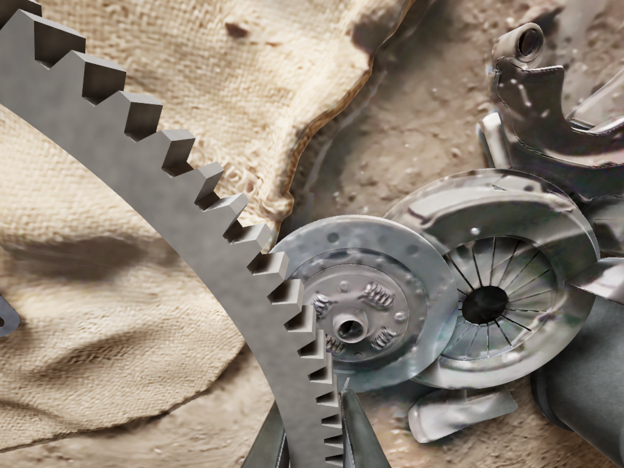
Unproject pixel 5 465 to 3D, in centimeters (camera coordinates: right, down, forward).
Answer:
(-27.1, 20.5, 24.4)

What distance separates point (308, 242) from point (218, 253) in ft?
0.551

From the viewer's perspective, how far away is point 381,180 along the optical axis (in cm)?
25.2

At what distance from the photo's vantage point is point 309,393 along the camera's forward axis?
6.3 cm

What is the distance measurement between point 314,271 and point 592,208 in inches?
11.60

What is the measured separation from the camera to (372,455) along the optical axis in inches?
2.45

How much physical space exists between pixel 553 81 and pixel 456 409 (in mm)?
323

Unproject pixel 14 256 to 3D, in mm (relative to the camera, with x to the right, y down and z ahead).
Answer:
(-210, 16, 196)

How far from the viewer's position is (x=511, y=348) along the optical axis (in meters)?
0.274

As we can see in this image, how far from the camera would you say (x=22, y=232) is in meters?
0.182

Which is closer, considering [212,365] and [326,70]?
[326,70]

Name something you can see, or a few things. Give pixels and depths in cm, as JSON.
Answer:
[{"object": "grey clutch pressure plate", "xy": [568, 255], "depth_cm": 22.9}, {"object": "dark toothed flywheel ring", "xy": [292, 359], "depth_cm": 6.0}]

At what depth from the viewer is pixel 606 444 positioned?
283mm

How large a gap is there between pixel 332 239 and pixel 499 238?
0.144 metres

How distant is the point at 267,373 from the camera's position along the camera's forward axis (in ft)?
0.201

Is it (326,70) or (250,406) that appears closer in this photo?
(326,70)

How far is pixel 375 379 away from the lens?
0.860 feet

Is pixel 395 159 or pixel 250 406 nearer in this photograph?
pixel 395 159
